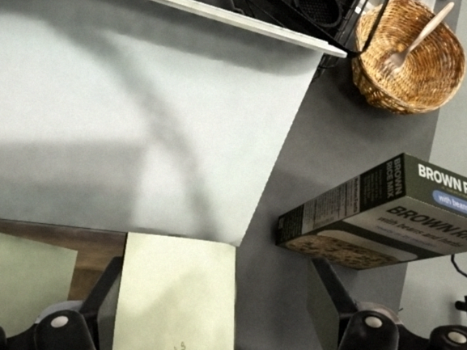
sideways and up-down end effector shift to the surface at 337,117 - Right 147 mm, up 31 mm.
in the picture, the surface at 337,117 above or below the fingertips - Above.
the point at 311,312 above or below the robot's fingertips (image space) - Below.
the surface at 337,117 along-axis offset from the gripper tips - 340 mm.
